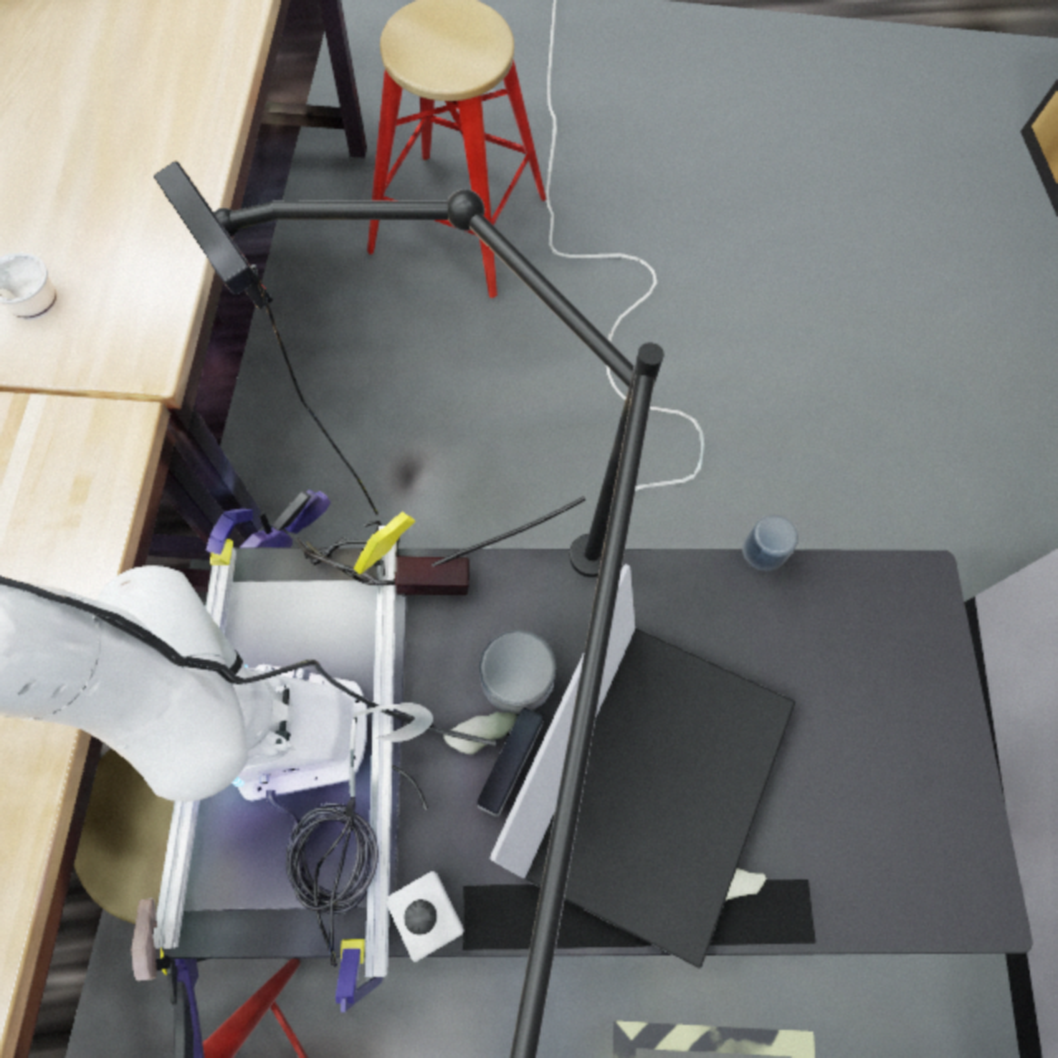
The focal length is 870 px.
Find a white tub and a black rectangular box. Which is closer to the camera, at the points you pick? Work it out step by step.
White tub: pixel (33, 295), depth ≈ 137.4 cm
Black rectangular box: pixel (493, 804), depth ≈ 116.2 cm
Comparison: 116.2 < 137.4
Closer: black rectangular box
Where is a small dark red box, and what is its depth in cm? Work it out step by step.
Position in the image: (414, 572)
Opposite edges: (395, 575), (469, 575)
Span in the image = 469 - 395 = 74 px
Real span ≈ 10.8 cm
Distance = focal length · real span / span in the image = 870 · 10.8 / 74 = 127.0 cm
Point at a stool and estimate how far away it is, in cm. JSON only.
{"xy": [455, 52], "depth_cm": 211.8}
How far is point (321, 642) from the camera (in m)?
1.28
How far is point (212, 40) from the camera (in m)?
1.68
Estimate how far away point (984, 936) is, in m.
1.16
